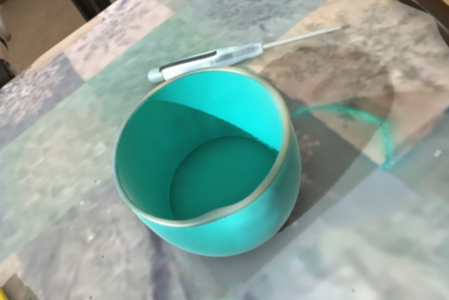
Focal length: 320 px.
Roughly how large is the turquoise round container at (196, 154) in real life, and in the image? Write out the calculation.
Actual span ~ 8.1 cm
Opposite edges: (179, 74), (234, 255)
Span in pixels = sqrt((234 - 179)**2 + (255 - 74)**2) = 189 px
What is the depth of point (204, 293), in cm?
14.2
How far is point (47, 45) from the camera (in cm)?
183.7
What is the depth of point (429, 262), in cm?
11.9
